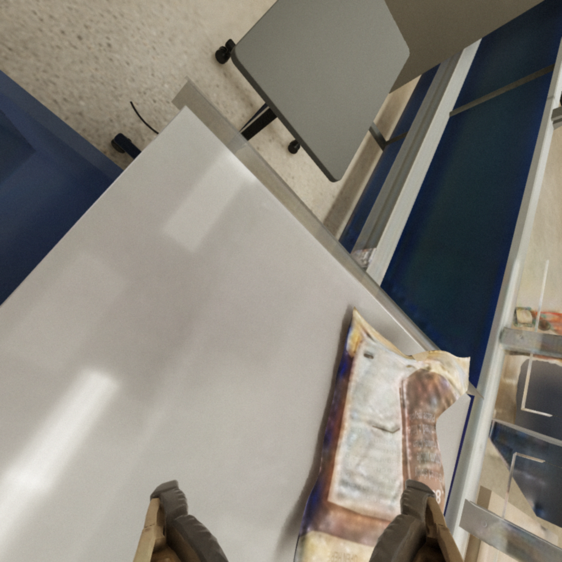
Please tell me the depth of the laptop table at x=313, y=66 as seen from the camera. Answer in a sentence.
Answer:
Seen from the camera, the laptop table at x=313, y=66 lies at a depth of 677 millimetres.
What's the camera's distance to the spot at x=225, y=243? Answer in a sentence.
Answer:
Looking through the camera, the spot at x=225, y=243 is about 268 millimetres away.
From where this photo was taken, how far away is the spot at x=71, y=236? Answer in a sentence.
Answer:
In this image, the depth of the spot at x=71, y=236 is roughly 203 millimetres.
